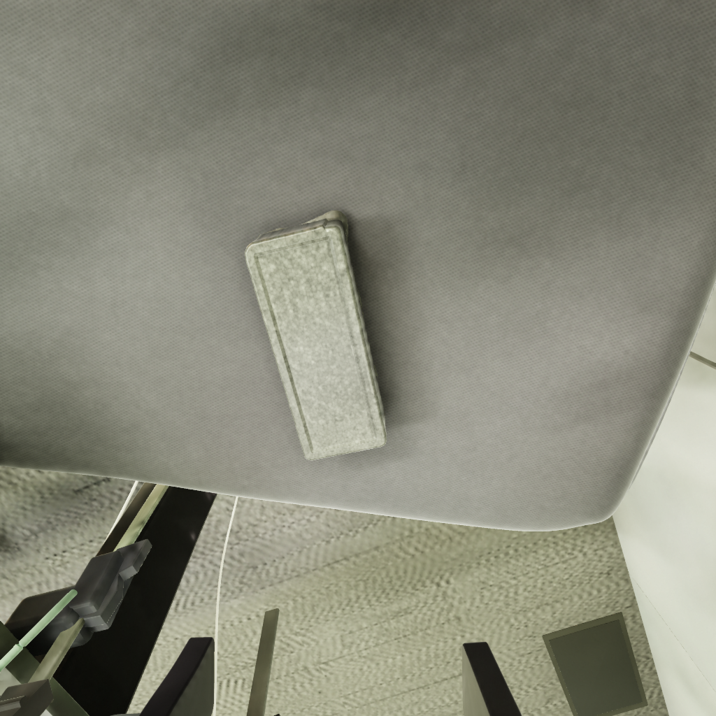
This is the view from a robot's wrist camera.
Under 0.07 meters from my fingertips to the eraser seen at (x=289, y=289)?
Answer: No.
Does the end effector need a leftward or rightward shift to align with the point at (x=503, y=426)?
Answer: The point at (x=503, y=426)? right.
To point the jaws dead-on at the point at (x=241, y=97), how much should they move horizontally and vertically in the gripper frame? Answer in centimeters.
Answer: The gripper should go 5.2 centimeters left and 22.3 centimeters up.
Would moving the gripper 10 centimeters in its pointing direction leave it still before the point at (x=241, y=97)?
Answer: No.
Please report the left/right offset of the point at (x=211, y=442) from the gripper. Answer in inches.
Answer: 3.5 inches left, more or less.
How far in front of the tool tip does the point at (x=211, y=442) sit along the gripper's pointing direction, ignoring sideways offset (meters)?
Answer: About 0.155 meters.
